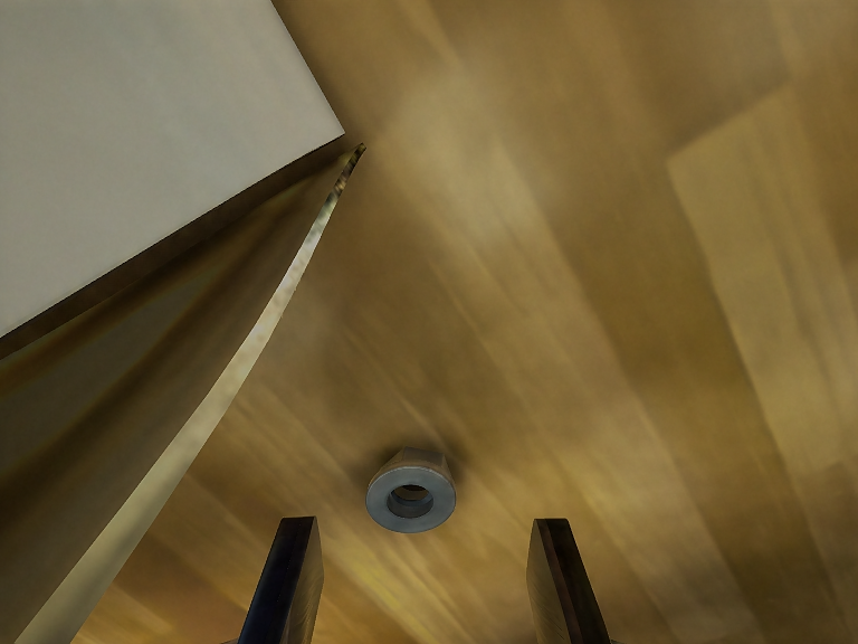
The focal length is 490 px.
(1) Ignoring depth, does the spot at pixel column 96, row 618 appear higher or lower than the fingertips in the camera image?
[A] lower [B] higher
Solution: A
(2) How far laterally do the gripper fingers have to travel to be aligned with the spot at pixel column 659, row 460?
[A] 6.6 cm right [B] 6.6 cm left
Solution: A
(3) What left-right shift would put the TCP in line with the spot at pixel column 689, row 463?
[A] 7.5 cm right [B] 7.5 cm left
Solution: A
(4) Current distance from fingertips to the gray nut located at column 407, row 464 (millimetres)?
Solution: 19 mm
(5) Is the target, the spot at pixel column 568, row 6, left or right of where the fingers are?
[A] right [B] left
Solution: A
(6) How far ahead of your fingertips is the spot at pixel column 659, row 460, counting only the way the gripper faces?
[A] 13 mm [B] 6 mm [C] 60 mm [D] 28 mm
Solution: D
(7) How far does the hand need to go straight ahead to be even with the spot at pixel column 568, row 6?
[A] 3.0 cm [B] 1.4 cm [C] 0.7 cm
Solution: A
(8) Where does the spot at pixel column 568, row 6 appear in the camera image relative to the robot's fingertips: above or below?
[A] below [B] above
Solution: B
